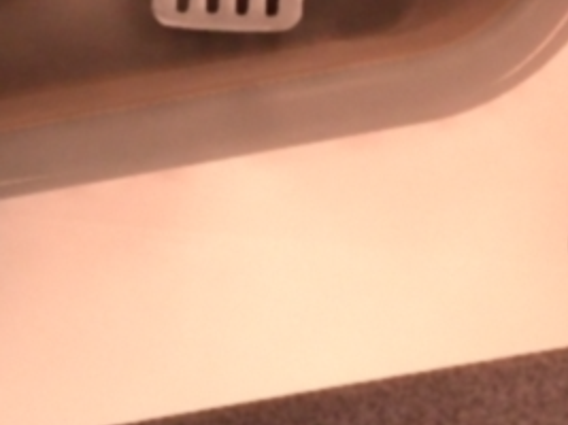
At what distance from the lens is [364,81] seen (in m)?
0.139

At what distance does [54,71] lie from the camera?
207 millimetres

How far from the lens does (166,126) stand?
140 millimetres

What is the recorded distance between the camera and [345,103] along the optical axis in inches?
5.49

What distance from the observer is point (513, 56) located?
13.8 centimetres

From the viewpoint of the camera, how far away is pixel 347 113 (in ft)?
0.459

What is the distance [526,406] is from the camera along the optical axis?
2.741ft
